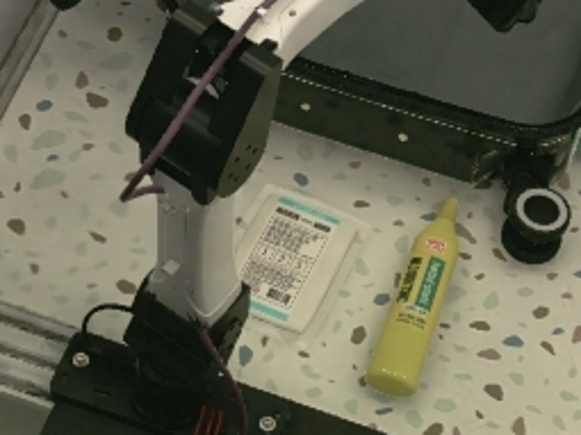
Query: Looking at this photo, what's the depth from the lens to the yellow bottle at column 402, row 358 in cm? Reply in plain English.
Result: Seen from the camera, the yellow bottle at column 402, row 358 lies at a depth of 285 cm.
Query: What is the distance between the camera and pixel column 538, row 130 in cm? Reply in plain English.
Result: From the lens, pixel column 538, row 130 is about 291 cm away.
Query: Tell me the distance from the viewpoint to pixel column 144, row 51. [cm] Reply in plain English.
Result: The distance between the lens and pixel column 144, row 51 is 307 cm.
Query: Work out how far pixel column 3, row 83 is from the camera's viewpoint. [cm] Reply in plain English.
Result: The depth of pixel column 3, row 83 is 310 cm.
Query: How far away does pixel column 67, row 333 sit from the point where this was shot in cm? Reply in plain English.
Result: Pixel column 67, row 333 sits 287 cm from the camera.
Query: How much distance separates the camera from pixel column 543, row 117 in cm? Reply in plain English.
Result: In camera coordinates, pixel column 543, row 117 has a depth of 305 cm.
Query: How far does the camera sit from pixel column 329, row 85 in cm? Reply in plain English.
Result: Pixel column 329, row 85 appears at a camera distance of 292 cm.
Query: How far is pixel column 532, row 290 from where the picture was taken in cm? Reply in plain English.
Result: In camera coordinates, pixel column 532, row 290 has a depth of 294 cm.
